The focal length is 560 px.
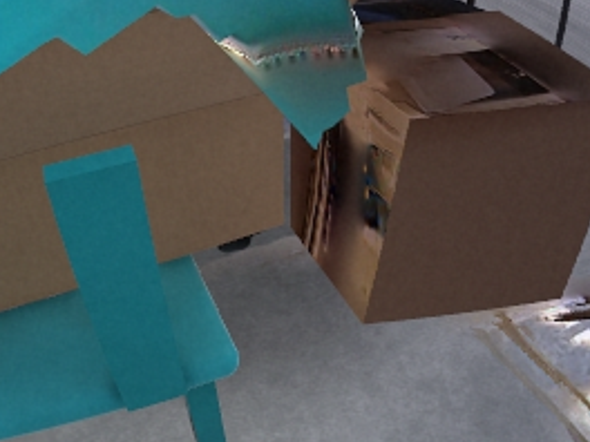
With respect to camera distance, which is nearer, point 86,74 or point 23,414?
point 86,74

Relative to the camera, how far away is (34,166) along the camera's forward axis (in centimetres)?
34.9

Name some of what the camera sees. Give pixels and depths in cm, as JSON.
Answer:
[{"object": "cardboard box", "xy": [457, 130], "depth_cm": 71.0}]

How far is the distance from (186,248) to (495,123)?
0.47 meters

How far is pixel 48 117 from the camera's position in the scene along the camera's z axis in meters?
0.30

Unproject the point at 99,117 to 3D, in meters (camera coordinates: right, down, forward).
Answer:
(-0.123, -0.064, 0.330)

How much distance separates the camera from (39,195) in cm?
36.4

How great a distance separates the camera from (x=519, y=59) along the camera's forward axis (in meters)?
0.79

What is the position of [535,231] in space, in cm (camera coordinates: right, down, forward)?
(39.2, 2.2, 85.0)

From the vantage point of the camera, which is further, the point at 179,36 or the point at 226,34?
the point at 179,36

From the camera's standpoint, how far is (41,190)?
362 millimetres

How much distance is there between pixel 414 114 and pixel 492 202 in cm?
20.6

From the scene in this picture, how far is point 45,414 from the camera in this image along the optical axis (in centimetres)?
34.3

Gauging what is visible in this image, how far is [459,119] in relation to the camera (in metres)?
0.70

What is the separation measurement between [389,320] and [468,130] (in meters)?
0.38

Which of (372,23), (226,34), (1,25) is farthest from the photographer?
(372,23)

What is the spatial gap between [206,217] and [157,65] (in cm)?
18.1

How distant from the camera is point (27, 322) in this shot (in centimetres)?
39.8
